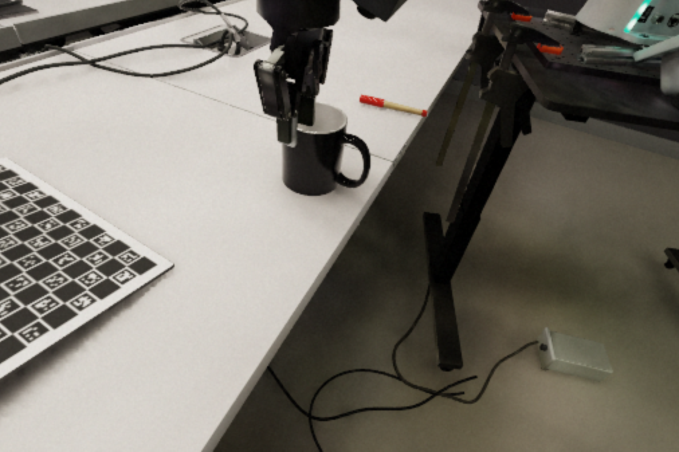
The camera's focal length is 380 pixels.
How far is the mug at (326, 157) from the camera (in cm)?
50.1
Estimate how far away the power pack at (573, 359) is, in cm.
114.0
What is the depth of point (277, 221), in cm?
46.1
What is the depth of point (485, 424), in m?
1.02
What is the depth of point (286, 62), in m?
0.34
